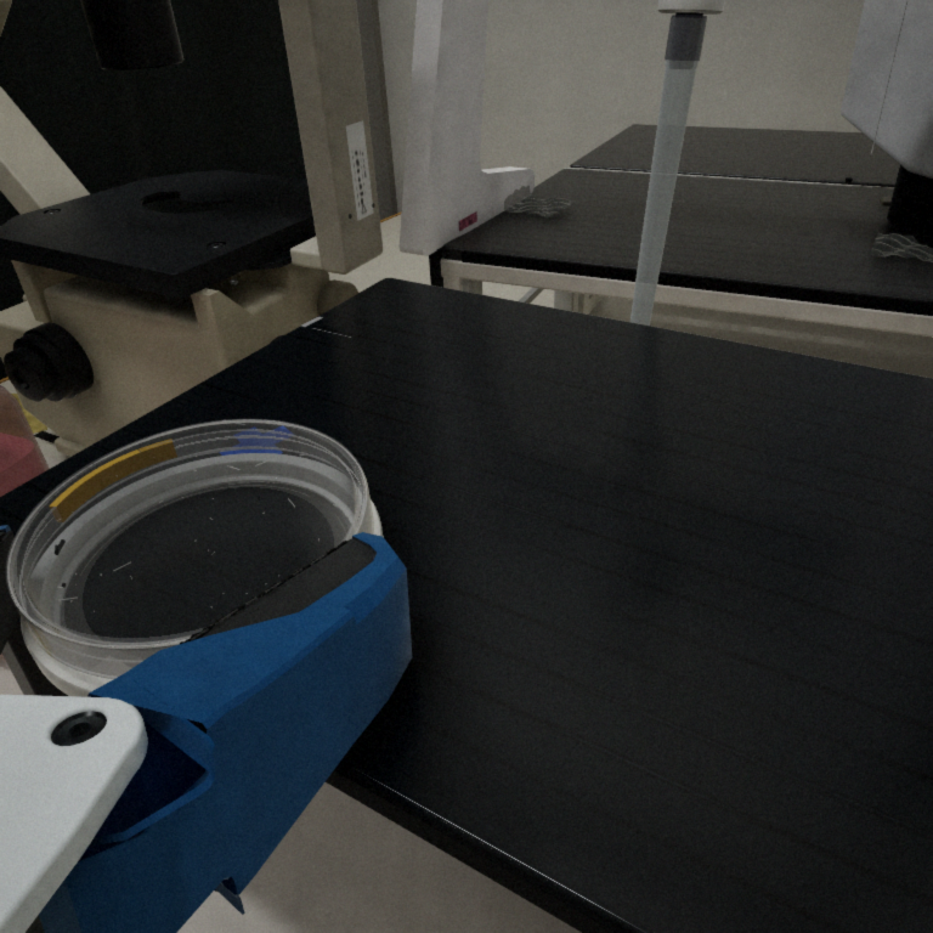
What is the depth gap between the gripper fingertips and the pipette controller at (683, 52), along the approach direction only?
(A) 19.5 cm (B) 35.1 cm
-> A
If I want the jaws centered on the pipette controller at (683, 52) vertically in the wrist view, how far up or down do I go?
(A) 13.6 cm up (B) 13.6 cm down
-> A
How far sideways must you move the gripper to be aligned with the pipette controller at (683, 52)?
(A) 14.7 cm right (B) 14.7 cm left
-> A
